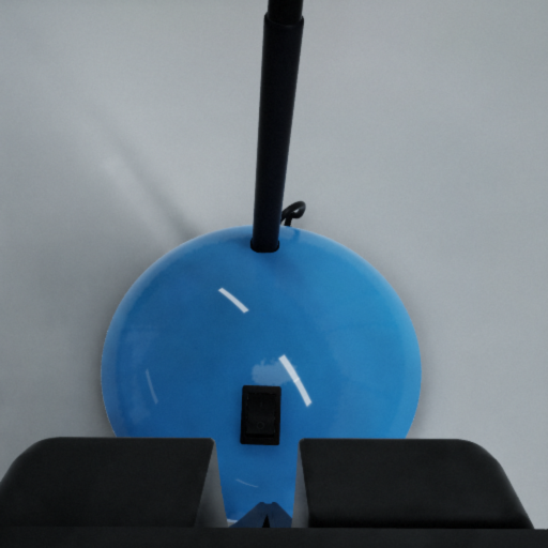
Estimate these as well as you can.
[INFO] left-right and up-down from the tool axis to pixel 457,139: 117 millimeters to the right and 74 millimeters up
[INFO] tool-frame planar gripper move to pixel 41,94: 160 millimeters to the left and 97 millimeters up
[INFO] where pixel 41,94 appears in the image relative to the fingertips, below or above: above
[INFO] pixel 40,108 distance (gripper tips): 306 millimeters
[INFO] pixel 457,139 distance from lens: 318 millimeters
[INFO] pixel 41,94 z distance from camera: 348 millimeters
